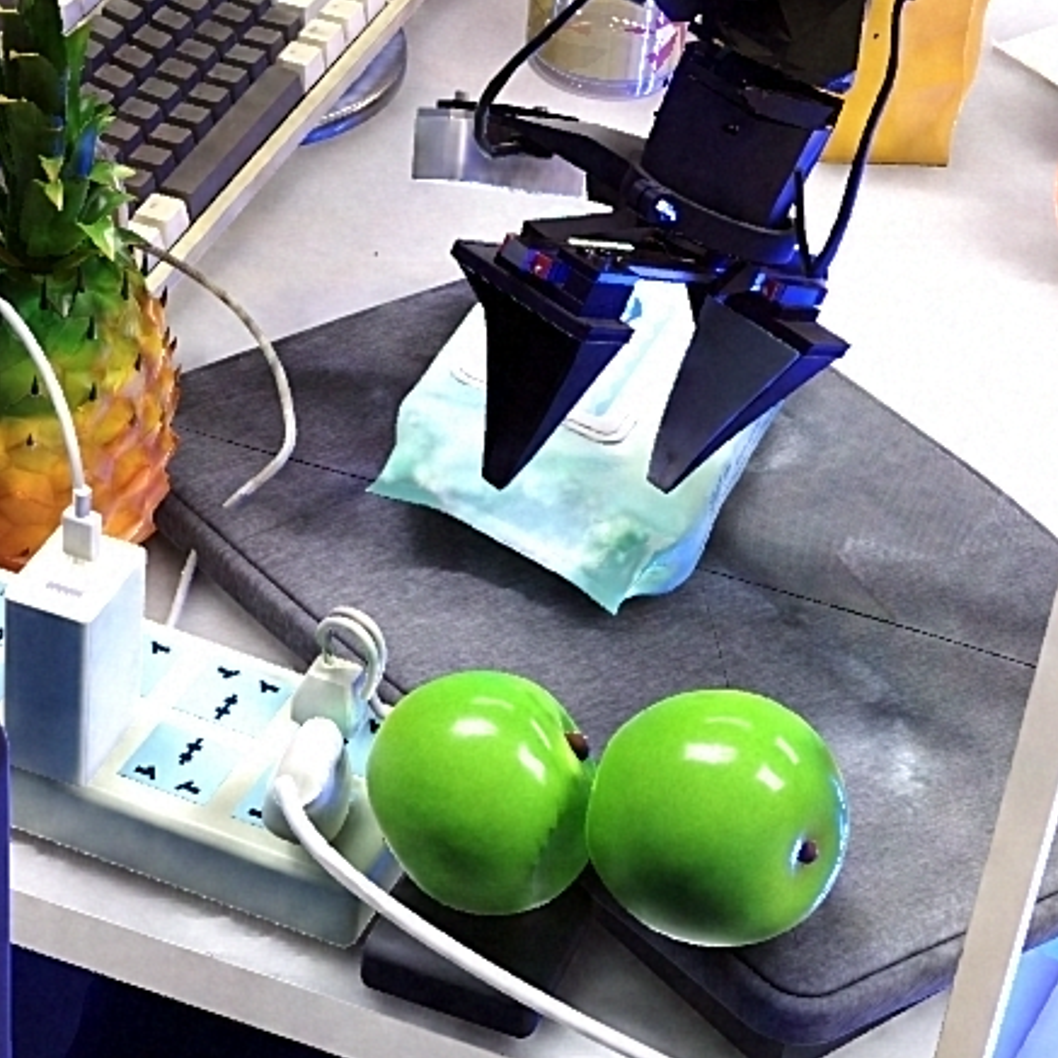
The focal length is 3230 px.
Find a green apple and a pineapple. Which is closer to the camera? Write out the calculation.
Green apple: pixel (475, 805), depth ≈ 99.3 cm
Pineapple: pixel (81, 269), depth ≈ 110.3 cm
Depths: 99.3 < 110.3
Answer: green apple
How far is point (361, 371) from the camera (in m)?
1.270
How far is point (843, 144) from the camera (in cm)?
147.5
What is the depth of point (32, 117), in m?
1.060
